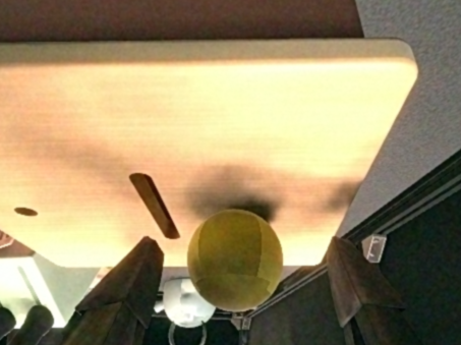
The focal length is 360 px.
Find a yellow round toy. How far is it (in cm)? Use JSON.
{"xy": [232, 253], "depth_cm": 11.2}
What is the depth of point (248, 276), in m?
0.114
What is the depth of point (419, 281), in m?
0.355
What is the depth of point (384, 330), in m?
0.098
